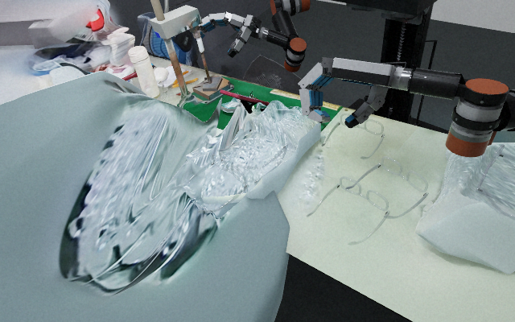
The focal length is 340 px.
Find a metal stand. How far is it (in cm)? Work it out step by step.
Pixel: (172, 23)
Opposite edges: (177, 8), (208, 104)
Span in the image = √((208 − 177)² + (104 − 8)²) = 101 px
Real span ≈ 32.0 cm
Depth = focal length × real span / span in the image = 340 × 32.0 / 101 = 107.7 cm
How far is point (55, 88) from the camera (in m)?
1.032
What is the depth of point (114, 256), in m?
0.773
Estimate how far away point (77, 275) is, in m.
0.725
